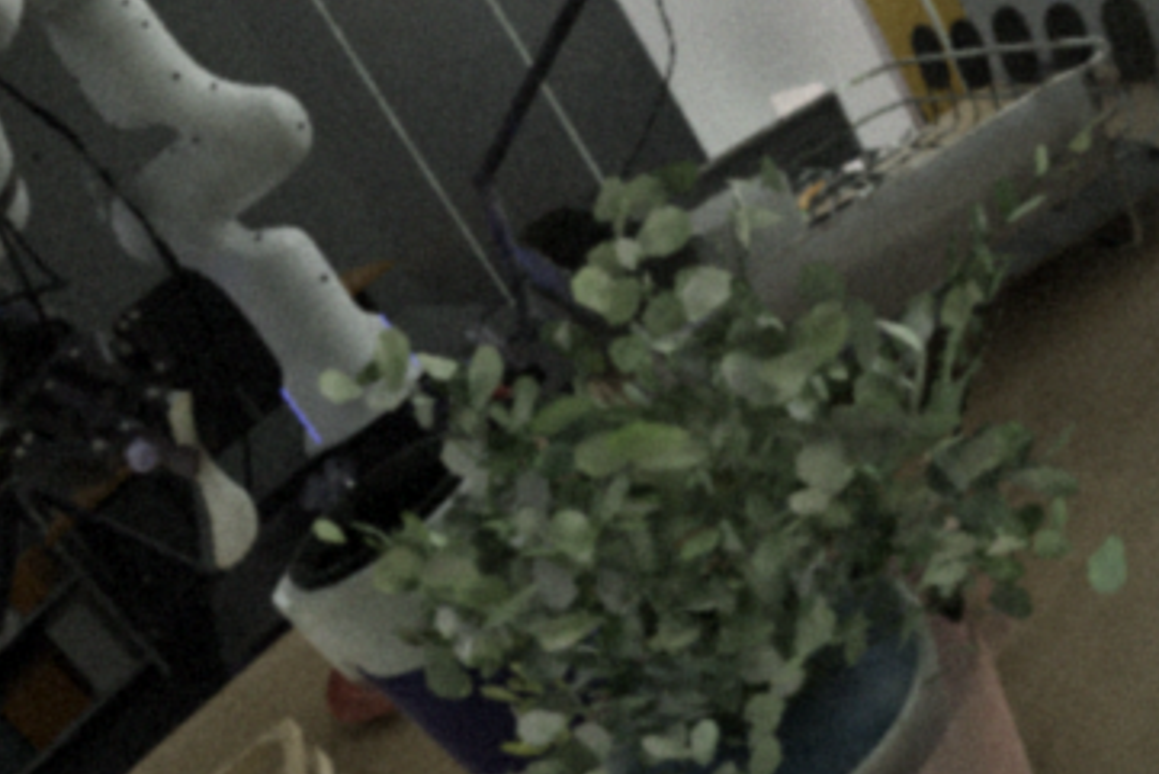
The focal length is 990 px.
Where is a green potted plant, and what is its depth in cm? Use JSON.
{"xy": [836, 698], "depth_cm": 25.8}
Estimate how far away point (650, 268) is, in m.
0.461
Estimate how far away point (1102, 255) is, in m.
0.566
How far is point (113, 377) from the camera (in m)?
0.491
